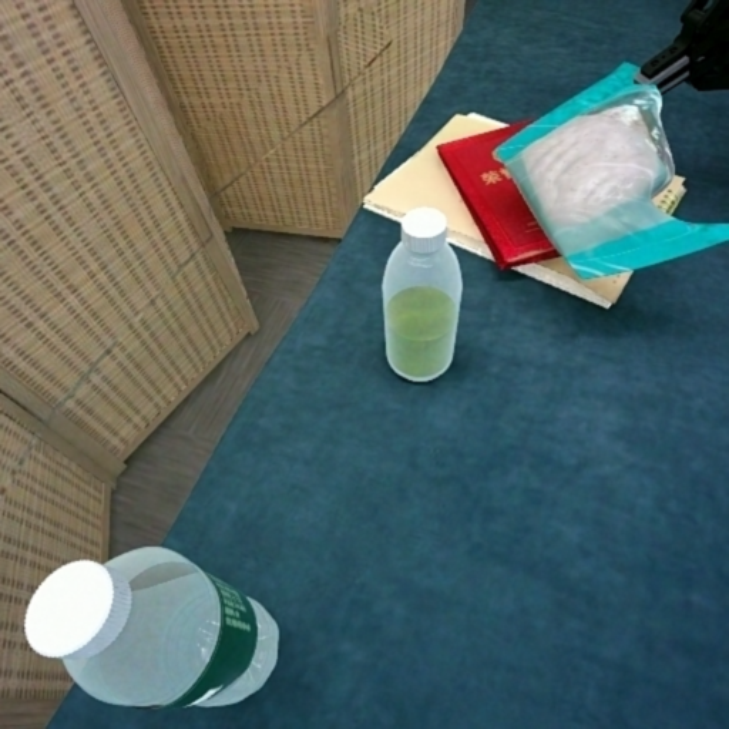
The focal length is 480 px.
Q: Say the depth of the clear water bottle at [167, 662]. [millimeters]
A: 189
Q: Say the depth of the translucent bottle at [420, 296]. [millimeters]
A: 337
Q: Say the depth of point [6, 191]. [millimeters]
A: 734
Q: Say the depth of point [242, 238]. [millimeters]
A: 1687
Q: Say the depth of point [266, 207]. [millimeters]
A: 1579
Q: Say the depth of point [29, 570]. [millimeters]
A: 818
